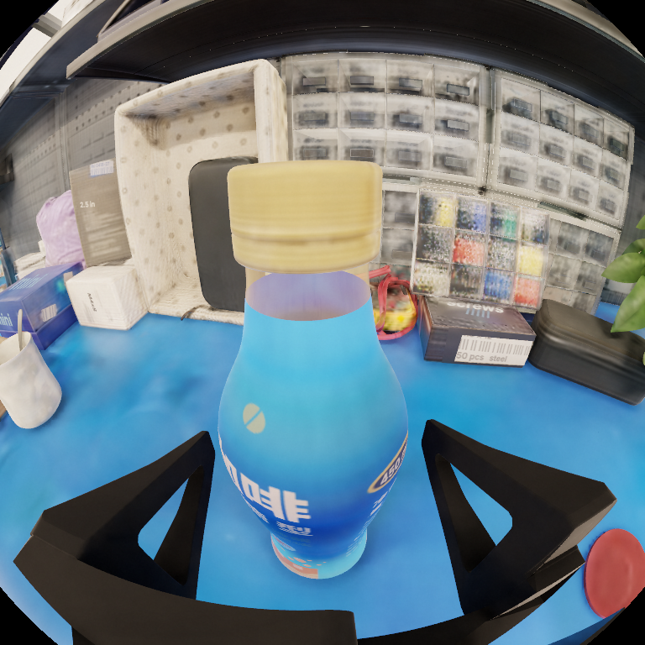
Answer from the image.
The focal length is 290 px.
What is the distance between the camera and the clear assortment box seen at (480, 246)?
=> 31.3 cm
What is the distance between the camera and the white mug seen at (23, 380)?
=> 18.4 cm
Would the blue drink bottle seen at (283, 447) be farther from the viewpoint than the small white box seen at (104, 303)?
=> no
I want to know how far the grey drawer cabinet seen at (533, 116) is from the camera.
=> 24.0 cm
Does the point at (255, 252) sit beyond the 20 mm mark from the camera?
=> yes
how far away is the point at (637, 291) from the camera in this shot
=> 19.1 cm
